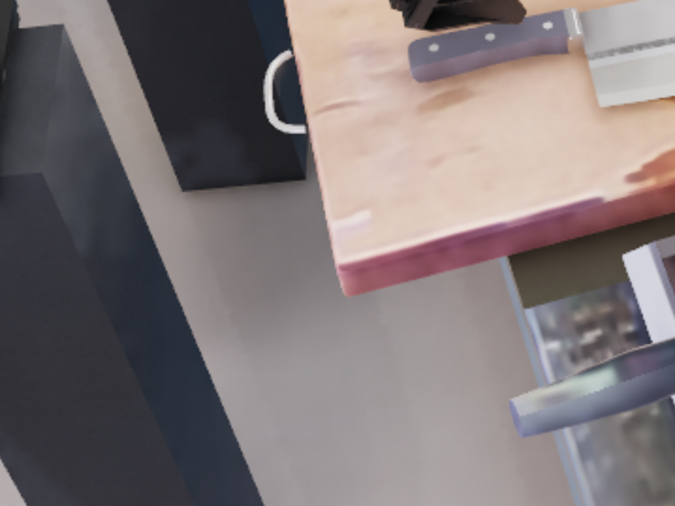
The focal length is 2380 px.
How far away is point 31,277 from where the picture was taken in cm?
174.7

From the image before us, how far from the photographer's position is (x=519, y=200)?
4.974 ft

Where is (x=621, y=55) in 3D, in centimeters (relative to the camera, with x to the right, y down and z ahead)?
(18.7, -13.0, 156.0)

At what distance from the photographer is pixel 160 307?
1.939 meters

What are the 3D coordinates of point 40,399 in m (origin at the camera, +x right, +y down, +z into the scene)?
(-0.233, 0.115, 1.875)

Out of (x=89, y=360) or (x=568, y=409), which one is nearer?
(x=568, y=409)

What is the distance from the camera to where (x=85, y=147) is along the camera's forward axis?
5.782ft

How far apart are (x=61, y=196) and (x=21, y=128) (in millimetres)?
55

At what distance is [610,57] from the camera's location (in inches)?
61.43

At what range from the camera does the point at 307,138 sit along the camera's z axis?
8.684 feet

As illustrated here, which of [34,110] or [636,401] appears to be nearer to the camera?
[636,401]

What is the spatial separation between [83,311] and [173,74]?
2.433 ft

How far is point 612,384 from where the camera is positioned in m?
1.276

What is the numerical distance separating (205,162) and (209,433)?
589 millimetres

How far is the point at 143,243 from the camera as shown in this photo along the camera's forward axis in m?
1.904

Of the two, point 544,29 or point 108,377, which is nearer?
point 544,29

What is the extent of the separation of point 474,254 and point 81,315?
0.387 metres
